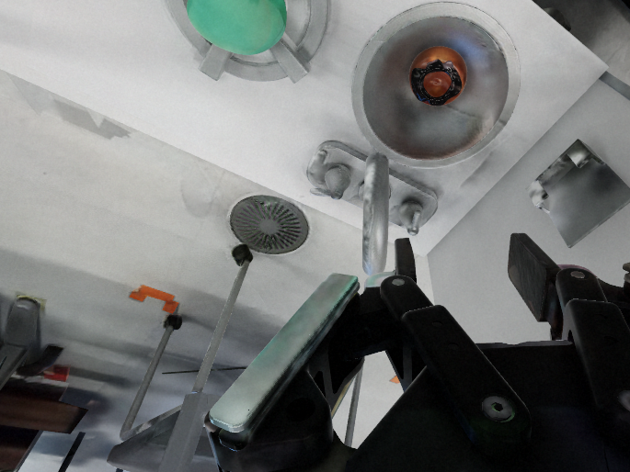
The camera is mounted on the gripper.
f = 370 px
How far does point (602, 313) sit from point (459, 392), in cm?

5

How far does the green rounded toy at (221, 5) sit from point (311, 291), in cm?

107

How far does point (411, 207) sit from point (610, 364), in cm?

34

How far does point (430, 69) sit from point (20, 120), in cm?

99

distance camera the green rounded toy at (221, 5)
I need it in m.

0.26

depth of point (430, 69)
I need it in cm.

34

